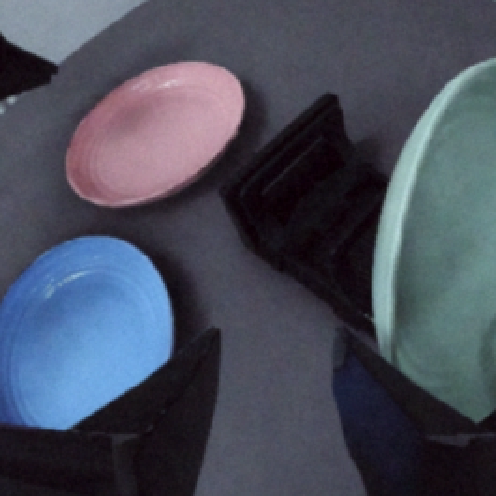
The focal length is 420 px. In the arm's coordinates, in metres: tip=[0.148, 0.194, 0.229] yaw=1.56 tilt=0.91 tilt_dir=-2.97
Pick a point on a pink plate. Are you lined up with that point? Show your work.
Pink plate: pixel (204, 102)
Going straight down, the gripper lands at: (325, 413)
Gap right in the image ~ -0.112 m
Gap up in the image ~ 0.318 m
Image right, in the arm's axes = (cos(yaw), sin(yaw)) = (cos(1.56), sin(1.56)) = (0.011, 1.000)
Image up, in the arm's axes = (-sin(yaw), cos(yaw)) = (-1.000, 0.011)
Move = gap right * image right + gap up * image up = -0.112 * (0.011, 1.000) + 0.318 * (-1.000, 0.011) = (-0.319, -0.109) m
Target = tip + move = (0.148, 0.194) + (-0.319, -0.109) = (-0.171, 0.085) m
Distance to move = sqrt((-0.319)**2 + (-0.109)**2) = 0.337 m
Lined up (within 0.02 m)? 0.337 >= 0.02, so no
